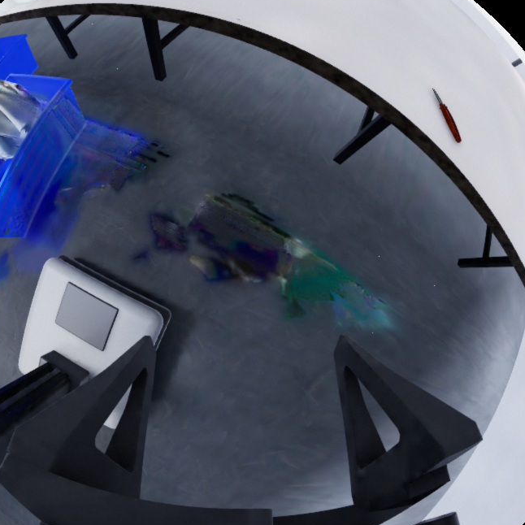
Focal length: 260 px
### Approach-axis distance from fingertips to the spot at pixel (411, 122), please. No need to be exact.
22 cm

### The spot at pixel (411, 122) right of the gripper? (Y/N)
Y

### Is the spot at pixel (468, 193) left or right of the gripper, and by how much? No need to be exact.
34 cm right

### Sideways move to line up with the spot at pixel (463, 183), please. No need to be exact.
32 cm right

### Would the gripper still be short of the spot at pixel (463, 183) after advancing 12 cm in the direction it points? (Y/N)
Y

